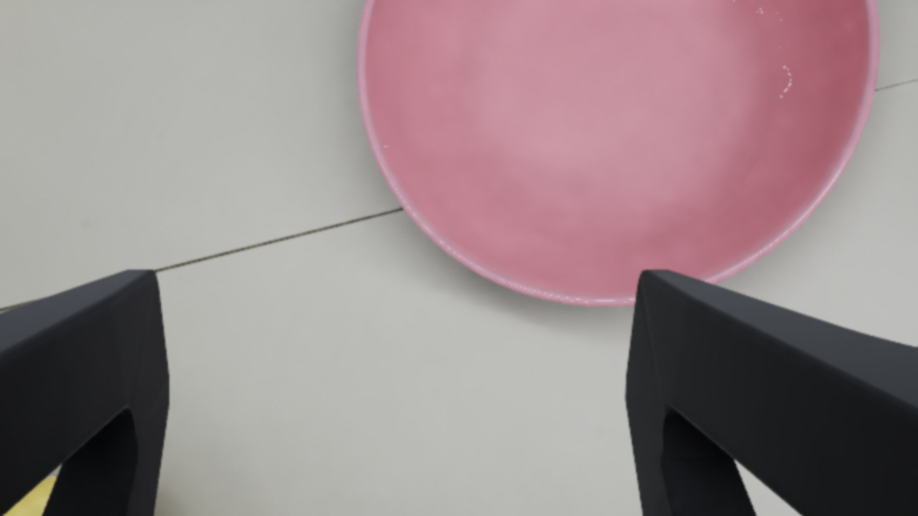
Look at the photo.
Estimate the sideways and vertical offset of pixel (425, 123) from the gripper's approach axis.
right: 10 mm, then down: 70 mm
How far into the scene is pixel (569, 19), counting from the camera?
351 mm
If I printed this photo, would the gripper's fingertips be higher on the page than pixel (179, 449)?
yes
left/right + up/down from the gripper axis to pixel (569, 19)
right: 54 mm, then down: 46 mm
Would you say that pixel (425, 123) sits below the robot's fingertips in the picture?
no
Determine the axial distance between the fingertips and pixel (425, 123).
228 mm
